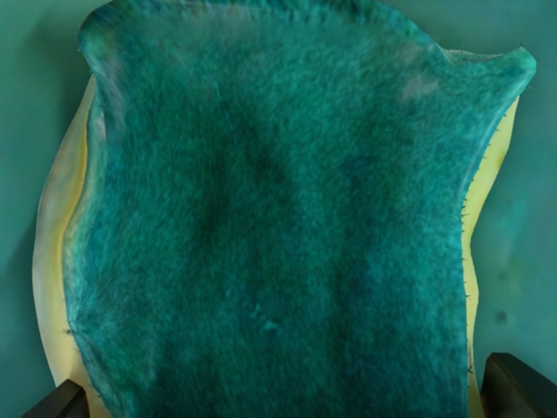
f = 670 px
**depth from camera for point column 400, row 113
I need it in centimetres.**
approximately 8.6 centimeters

**How far from the camera would you say point column 174, row 76 is? I need it in centimetres.**
approximately 9.4 centimeters

**Is point column 0, row 165 nearer the camera than point column 231, row 17, or is it the reverse?**
point column 231, row 17

**Please estimate how far point column 0, row 165 lies from point column 465, row 343. I need it in centimetres.**
approximately 7.8 centimeters

**At what distance from the camera does point column 267, row 406 appear? I need it in centimetres.**
approximately 7.8 centimeters

